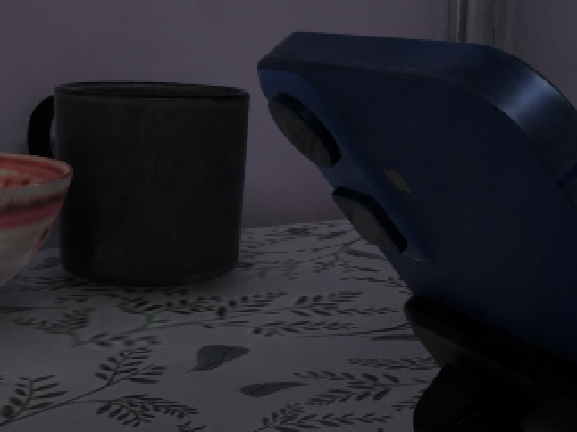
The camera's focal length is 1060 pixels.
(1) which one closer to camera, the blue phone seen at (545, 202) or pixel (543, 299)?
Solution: the blue phone seen at (545, 202)
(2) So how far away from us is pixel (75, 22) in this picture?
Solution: 590 millimetres
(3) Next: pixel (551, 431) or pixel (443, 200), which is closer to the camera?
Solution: pixel (443, 200)
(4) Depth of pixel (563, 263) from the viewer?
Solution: 132 millimetres
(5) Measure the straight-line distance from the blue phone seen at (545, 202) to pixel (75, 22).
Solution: 501 millimetres
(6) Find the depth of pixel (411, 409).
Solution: 353 millimetres
